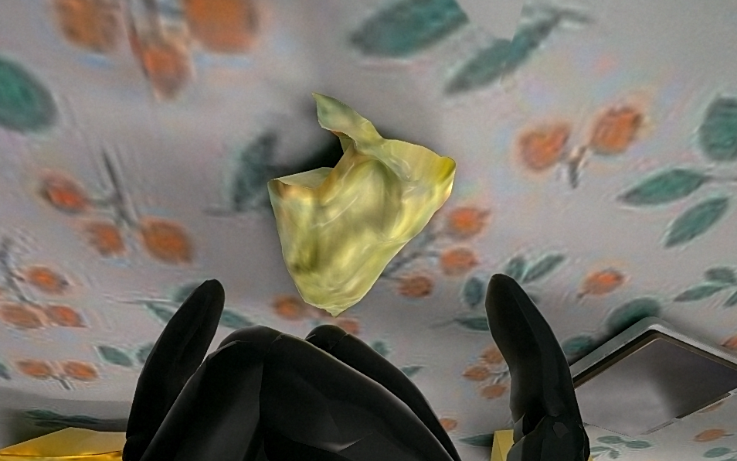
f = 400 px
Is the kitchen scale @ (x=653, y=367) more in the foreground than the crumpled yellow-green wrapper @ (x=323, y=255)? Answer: Nope.
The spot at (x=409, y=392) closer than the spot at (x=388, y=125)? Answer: Yep.
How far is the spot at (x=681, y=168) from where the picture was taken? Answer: 18.2 centimeters.
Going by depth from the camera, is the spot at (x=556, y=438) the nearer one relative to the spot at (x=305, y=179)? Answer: Yep.
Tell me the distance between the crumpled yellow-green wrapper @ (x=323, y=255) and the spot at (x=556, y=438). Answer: 10.3 centimeters.
